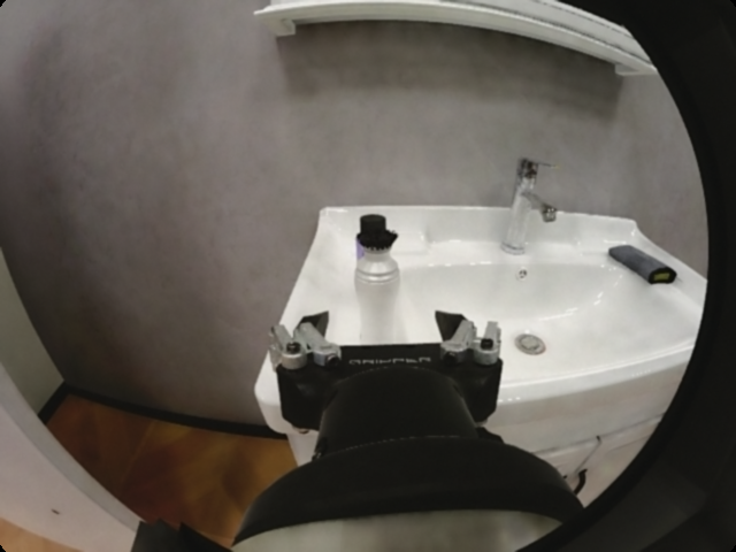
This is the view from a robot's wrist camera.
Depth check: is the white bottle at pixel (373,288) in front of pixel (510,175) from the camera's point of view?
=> yes
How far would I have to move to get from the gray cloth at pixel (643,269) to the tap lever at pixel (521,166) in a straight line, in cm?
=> Approximately 33.8 centimeters.
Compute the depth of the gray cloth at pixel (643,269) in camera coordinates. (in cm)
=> 46.6 centimeters.
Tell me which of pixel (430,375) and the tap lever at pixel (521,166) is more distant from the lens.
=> The tap lever at pixel (521,166) is the farther one.
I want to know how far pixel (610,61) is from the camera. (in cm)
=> Its depth is about 45.2 centimeters.
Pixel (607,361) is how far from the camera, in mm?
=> Approximately 423 millimeters.
